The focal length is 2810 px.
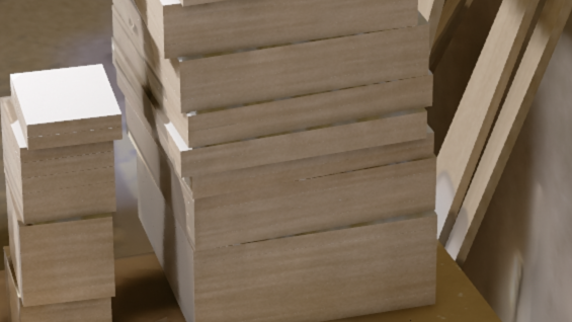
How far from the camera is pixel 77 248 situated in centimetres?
311.7

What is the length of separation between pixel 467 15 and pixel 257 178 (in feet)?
4.060

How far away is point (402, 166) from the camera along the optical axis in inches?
131.40

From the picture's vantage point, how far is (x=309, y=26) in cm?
321.9

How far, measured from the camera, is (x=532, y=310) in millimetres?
4397

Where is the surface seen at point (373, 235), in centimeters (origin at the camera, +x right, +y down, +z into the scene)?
(10.4, 8.9, 336.0)

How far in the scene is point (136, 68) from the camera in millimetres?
3398

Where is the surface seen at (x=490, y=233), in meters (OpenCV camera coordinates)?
(0.329, 0.116, 4.513)

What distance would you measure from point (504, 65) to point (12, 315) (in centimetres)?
97.3

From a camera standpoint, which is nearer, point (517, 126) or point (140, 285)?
point (140, 285)

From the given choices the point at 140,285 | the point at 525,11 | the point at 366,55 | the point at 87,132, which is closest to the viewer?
the point at 87,132

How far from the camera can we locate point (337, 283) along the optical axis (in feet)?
11.087

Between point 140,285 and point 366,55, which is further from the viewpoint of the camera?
point 140,285

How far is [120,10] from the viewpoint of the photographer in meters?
3.429

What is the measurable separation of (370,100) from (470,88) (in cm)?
71.2

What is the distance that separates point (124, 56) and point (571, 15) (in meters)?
0.876

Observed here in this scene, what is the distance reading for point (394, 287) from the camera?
340.5cm
